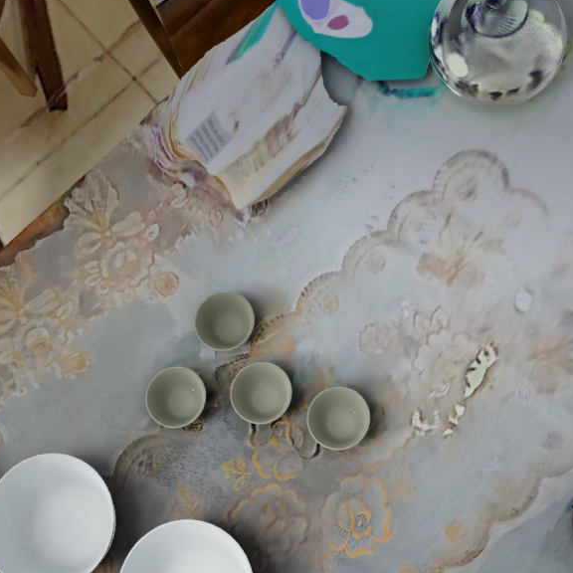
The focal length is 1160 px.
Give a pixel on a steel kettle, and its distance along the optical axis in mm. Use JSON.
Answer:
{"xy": [524, 37], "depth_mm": 1116}

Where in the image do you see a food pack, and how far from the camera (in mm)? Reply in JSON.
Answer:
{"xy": [232, 128], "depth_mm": 1208}

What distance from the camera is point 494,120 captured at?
120.5 cm

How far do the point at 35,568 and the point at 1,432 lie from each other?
0.15 m

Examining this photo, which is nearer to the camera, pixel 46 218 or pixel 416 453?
pixel 416 453

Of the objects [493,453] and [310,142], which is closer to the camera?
[493,453]

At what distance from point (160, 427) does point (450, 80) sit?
1.501 ft

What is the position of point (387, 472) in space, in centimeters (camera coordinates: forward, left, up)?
(112.9, -9.9, -18.2)

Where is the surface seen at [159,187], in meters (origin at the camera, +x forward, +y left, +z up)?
(1.251, 0.137, 0.107)

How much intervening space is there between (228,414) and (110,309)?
6.77 inches

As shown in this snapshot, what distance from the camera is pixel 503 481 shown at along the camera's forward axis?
43.58 inches

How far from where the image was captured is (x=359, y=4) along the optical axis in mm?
1241

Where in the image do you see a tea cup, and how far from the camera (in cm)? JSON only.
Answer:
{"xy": [325, 419], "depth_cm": 114.7}

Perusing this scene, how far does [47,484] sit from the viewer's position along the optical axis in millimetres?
1168

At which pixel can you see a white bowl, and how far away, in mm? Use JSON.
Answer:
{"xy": [39, 506], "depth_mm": 1169}

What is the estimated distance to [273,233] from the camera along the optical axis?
1215mm

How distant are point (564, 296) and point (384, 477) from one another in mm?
252

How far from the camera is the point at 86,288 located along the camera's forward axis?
1234mm

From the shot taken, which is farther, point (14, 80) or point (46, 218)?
point (14, 80)

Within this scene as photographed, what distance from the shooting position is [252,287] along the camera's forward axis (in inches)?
47.35

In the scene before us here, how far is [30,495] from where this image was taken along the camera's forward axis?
1164mm
